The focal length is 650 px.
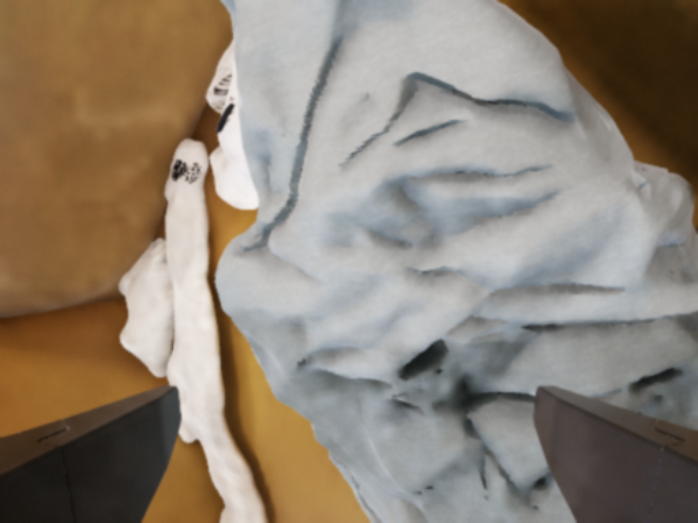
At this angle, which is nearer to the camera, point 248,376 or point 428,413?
point 428,413

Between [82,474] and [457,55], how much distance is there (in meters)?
0.173

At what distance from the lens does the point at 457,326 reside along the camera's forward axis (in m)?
0.242

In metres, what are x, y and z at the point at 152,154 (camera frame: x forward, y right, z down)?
(0.499, -0.150, -0.082)

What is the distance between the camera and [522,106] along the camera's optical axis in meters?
0.231

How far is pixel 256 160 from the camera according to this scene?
26.6 centimetres

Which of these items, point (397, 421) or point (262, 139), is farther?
point (397, 421)

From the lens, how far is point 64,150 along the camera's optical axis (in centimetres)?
43.7

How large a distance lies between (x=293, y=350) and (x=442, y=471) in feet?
0.294

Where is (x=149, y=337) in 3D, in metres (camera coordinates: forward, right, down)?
(0.568, -0.173, 0.066)

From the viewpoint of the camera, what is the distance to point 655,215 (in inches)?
8.73

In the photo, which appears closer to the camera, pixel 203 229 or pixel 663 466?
pixel 663 466

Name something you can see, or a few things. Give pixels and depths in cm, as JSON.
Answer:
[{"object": "long white sock", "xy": [235, 471], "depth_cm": 52.4}]

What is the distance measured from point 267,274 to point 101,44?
22.2 cm

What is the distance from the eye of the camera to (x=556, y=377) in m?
0.251

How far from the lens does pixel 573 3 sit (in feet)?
0.991

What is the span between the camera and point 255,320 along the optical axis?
0.903ft

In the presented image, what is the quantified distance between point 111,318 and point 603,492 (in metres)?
0.575
